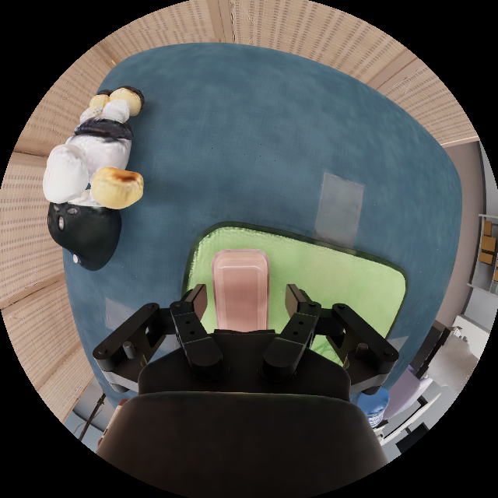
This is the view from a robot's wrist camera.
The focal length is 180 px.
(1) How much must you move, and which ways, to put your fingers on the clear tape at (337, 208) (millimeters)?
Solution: To get to the clear tape at (337, 208): 92 millimetres to the right, 78 millimetres up and 25 millimetres forward.
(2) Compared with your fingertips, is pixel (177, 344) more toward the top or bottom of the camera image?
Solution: Pixel (177, 344) is nearer the bottom of the camera image than the fingertips.
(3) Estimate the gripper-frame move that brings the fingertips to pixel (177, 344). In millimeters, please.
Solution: Roughly 85 millimetres to the left, 81 millimetres down and 18 millimetres forward.
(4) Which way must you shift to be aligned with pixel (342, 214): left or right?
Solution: Right, judging by the image.
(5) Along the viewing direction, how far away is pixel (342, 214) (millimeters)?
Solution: That's 162 millimetres.
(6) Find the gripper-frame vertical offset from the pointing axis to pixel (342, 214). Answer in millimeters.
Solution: For the arm to point straight at pixel (342, 214), its up/down shift in the gripper frame is 72 millimetres up.
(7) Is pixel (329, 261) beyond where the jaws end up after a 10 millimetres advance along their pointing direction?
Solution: Yes.
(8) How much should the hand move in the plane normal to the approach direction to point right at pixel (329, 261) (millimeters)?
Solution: The move is 84 millimetres to the right and 24 millimetres up.
